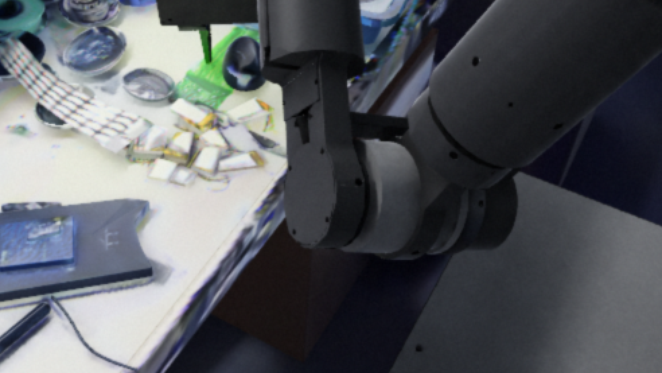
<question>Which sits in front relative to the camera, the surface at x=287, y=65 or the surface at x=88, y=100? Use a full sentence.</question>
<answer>When the surface at x=287, y=65 and the surface at x=88, y=100 are compared by distance to the camera, the closer is the surface at x=287, y=65.</answer>
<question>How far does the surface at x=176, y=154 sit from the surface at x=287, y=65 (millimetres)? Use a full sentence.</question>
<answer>The Euclidean distance from the surface at x=287, y=65 to the surface at x=176, y=154 measures 259 mm.</answer>
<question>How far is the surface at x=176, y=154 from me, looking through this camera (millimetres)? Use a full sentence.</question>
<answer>The camera is separated from the surface at x=176, y=154 by 734 mm.</answer>
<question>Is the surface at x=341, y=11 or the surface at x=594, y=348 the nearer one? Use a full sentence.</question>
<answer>Between the surface at x=341, y=11 and the surface at x=594, y=348, the lens is nearest to the surface at x=341, y=11.</answer>
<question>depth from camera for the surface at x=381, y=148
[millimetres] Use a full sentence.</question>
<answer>The surface at x=381, y=148 sits 491 mm from the camera.</answer>
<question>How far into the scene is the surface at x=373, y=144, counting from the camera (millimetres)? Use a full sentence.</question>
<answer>The distance from the camera to the surface at x=373, y=144 comes out to 492 mm.</answer>
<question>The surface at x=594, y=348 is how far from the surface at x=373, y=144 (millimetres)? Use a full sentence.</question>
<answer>Between the surface at x=373, y=144 and the surface at x=594, y=348, the distance is 771 mm.</answer>
